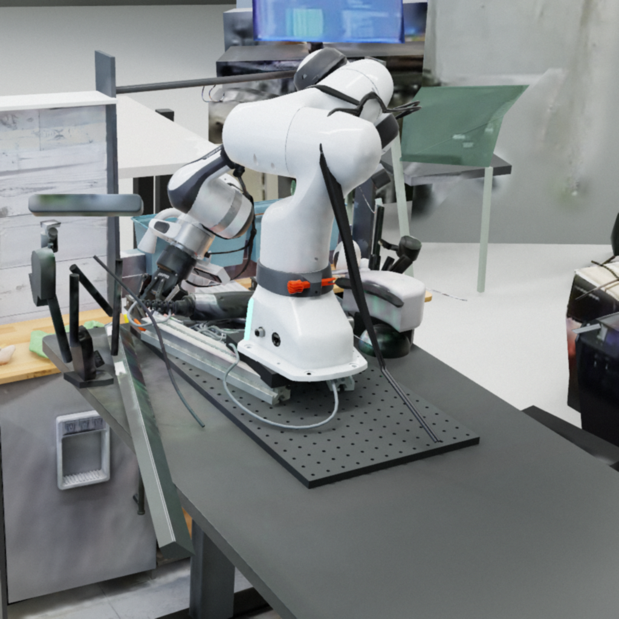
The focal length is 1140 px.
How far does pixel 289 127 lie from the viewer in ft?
5.583

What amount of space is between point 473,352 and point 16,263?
75.39 inches

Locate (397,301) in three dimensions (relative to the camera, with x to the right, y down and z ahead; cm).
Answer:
(15.3, -1.3, 198.0)

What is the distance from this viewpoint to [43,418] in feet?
7.353

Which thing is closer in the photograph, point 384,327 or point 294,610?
point 294,610

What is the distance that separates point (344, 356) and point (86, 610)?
1029 millimetres

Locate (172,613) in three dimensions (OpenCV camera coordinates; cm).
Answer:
(-27.8, 61.9, 231.0)

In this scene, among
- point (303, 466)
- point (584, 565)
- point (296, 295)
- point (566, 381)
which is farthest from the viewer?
point (566, 381)

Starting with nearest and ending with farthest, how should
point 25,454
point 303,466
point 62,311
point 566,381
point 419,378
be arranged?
1. point 303,466
2. point 419,378
3. point 25,454
4. point 62,311
5. point 566,381

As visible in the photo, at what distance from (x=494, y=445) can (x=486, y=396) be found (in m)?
0.170

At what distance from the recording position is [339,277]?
9.124 ft

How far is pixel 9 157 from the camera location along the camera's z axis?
2.275 meters

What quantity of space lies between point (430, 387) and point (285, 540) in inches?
21.14

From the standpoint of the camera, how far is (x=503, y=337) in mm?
4003

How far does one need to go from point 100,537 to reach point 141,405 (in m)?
0.761

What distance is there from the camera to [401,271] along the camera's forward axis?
85.40 inches

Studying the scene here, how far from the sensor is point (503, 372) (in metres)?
3.717

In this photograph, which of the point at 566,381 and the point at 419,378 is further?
the point at 566,381

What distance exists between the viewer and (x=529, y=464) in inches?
66.35

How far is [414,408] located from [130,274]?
41.53 inches

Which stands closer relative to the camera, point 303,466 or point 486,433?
point 303,466

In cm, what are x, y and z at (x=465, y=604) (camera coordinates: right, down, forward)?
(18.6, 35.1, 135.4)

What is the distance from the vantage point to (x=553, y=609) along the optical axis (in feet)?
4.447
